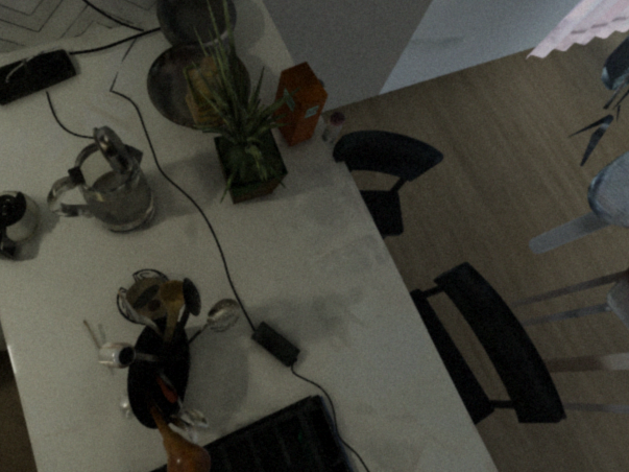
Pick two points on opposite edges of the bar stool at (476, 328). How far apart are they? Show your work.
True size ≈ 43.3 cm
Endpoints: (447, 270), (523, 422)
Apparent size = √((523 - 447)² + (422 - 270)²) = 170 px
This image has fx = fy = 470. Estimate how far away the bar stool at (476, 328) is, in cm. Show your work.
Depth = focal length × true size / apparent size = 470 × 43.3 / 170 = 119.7 cm
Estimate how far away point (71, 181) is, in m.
0.961
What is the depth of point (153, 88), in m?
1.229
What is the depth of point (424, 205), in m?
2.333
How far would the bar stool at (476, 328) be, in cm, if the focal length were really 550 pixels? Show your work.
Depth = focal length × true size / apparent size = 550 × 43.3 / 170 = 140.1 cm
